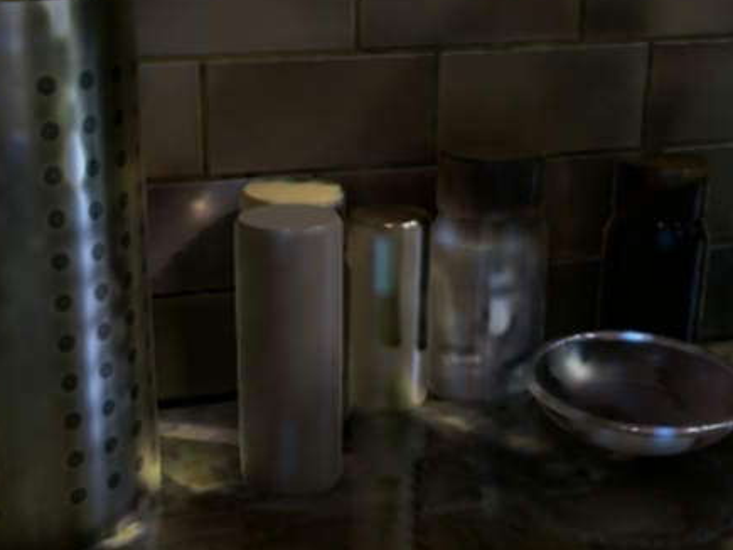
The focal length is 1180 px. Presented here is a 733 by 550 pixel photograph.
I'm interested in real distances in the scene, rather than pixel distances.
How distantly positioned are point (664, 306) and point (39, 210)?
28.5 cm

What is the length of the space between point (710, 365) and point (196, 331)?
216 millimetres

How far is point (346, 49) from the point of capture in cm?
49.0

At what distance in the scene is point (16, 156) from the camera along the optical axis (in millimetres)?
344

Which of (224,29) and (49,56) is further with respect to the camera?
(224,29)

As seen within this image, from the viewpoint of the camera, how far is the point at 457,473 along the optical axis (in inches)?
17.71

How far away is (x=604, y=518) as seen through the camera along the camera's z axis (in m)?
0.42

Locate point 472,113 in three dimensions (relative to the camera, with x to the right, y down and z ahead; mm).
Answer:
(46, -70, 517)

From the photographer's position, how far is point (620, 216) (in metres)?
0.52

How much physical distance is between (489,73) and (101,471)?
242 mm

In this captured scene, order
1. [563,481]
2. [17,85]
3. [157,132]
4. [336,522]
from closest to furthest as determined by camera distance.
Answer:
[17,85], [336,522], [563,481], [157,132]

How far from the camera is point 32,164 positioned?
347mm

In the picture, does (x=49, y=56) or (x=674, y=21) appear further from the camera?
(x=674, y=21)

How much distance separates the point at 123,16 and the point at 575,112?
0.774 ft

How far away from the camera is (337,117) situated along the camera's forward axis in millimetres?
496

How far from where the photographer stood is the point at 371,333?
1.614ft

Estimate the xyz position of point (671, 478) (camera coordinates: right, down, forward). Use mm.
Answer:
(115, 76, 449)
